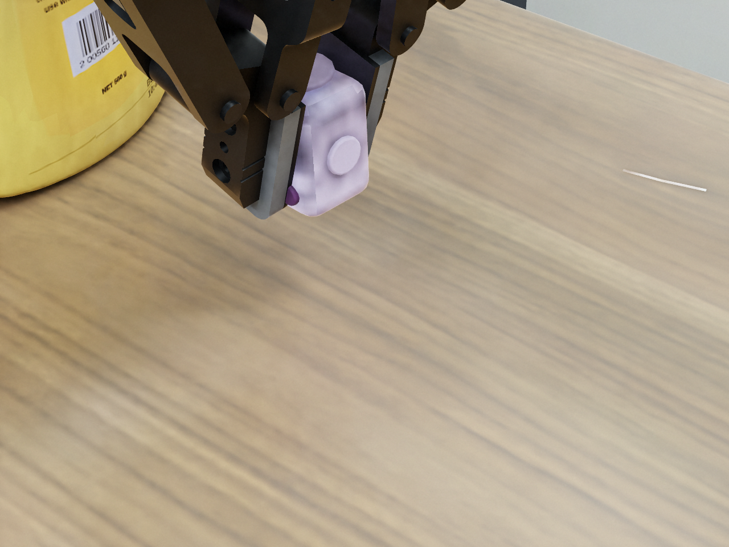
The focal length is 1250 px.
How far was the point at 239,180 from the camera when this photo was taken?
11.62 inches

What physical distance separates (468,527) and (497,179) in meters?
0.136

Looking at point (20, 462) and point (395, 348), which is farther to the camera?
point (395, 348)

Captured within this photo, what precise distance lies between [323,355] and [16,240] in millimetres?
104

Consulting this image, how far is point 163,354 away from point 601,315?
0.118 meters

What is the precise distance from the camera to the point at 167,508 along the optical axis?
0.948 ft

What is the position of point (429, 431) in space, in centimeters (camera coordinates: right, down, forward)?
(1.6, 3.9, 30.7)

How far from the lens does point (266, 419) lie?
12.22 inches

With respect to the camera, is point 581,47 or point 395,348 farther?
point 581,47

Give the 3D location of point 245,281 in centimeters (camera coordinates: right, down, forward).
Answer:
(-3.4, 0.2, 35.1)

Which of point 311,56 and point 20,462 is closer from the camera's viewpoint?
point 311,56

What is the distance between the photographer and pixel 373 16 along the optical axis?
0.294 meters

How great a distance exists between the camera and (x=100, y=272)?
35.5 centimetres

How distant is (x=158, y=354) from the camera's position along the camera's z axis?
329mm

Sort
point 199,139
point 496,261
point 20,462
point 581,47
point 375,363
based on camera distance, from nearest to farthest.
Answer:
point 20,462
point 375,363
point 496,261
point 199,139
point 581,47

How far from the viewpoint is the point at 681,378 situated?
1.050 feet

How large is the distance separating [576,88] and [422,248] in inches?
4.07

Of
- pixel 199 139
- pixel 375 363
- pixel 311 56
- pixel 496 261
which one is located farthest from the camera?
pixel 199 139

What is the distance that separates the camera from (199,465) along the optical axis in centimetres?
29.9

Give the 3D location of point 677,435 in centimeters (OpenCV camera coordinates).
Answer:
(7.6, 3.9, 30.5)

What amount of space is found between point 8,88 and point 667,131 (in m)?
0.207

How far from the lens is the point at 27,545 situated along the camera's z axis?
28.1cm

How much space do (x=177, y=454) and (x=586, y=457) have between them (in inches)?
3.86
